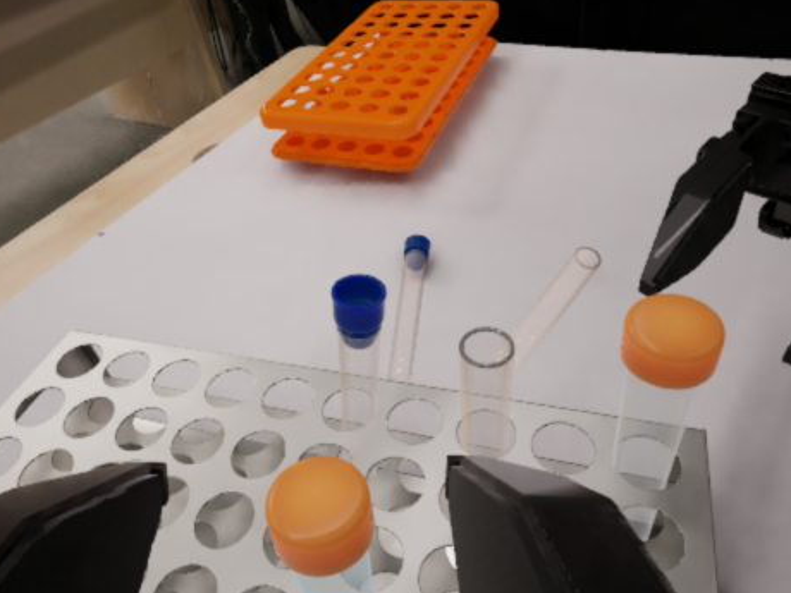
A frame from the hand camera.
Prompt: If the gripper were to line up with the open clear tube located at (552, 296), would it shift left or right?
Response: Right

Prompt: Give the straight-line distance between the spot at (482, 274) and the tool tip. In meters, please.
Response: Approximately 0.298 meters

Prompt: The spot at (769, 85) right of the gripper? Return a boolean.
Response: True

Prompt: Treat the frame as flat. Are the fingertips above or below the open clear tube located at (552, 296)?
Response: Below

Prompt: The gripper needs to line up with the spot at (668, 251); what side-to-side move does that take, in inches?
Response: 3.6 inches to the right

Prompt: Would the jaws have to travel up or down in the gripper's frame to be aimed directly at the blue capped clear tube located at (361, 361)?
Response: Down

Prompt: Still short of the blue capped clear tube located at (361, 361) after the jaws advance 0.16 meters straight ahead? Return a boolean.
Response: False

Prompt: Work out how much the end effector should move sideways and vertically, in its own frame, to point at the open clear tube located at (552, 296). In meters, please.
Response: 0.103 meters to the right / 0.042 meters down

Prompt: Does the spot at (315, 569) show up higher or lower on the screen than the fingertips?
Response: Lower

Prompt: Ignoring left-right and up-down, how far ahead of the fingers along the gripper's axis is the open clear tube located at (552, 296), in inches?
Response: Approximately 9.4 inches

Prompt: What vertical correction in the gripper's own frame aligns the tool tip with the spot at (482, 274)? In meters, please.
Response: 0.041 meters down

